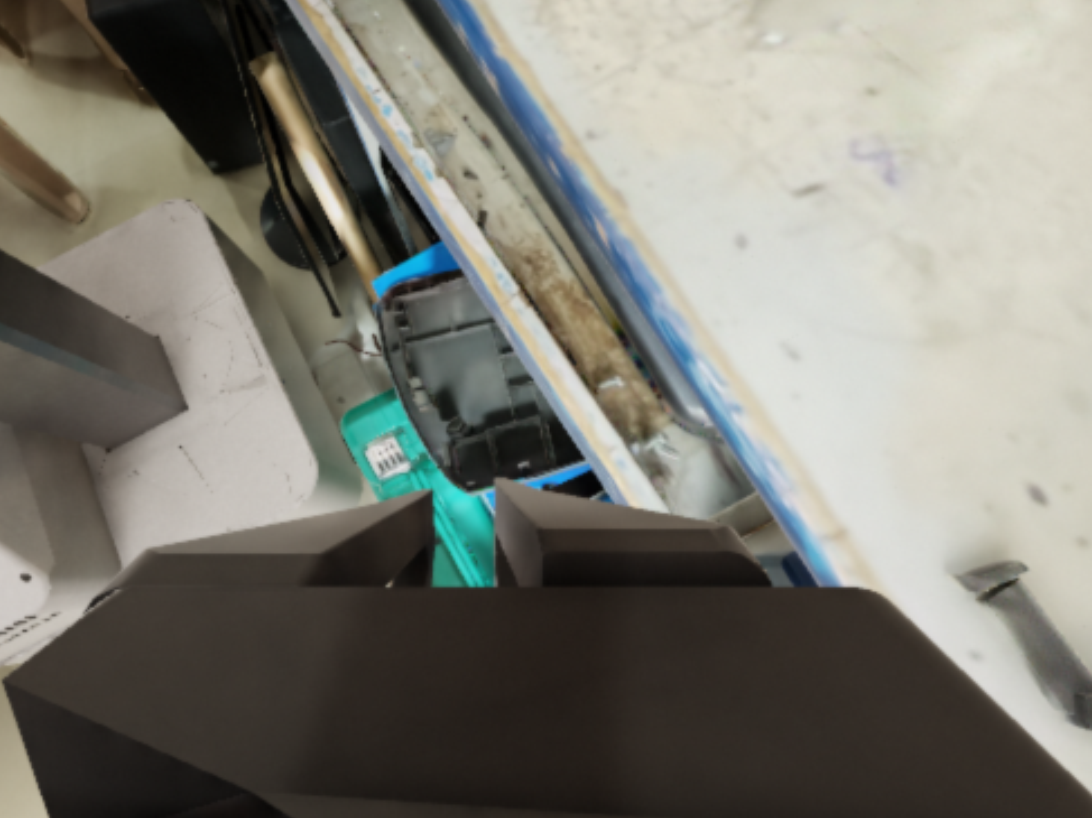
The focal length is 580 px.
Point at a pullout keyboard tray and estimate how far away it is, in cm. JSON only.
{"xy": [364, 19], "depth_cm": 28.2}
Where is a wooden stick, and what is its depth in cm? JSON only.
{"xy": [362, 256], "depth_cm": 86.2}
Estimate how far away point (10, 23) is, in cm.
126.7
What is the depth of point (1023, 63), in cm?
14.3
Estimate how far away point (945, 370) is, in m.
0.13
